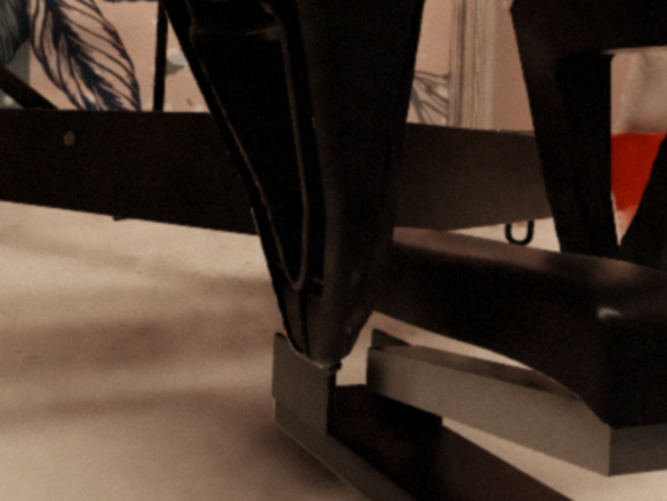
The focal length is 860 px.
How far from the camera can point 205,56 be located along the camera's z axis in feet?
0.533

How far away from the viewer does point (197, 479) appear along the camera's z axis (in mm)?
184

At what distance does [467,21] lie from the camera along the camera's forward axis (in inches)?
43.38

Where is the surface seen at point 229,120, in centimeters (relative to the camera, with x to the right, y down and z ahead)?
(-2.0, -2.5, 16.2)

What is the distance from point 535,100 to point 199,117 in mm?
194

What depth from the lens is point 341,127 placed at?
13.3cm

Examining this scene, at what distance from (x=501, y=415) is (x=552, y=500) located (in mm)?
25

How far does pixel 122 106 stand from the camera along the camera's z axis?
2.896ft

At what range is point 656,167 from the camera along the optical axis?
0.589 feet

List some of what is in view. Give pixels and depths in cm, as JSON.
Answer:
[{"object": "black dish rack", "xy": [31, 148], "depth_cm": 43.1}]

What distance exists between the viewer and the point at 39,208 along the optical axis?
25.21 inches

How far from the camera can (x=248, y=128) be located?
0.163 meters

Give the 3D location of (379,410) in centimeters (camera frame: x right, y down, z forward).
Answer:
(0.9, 3.6, 21.2)
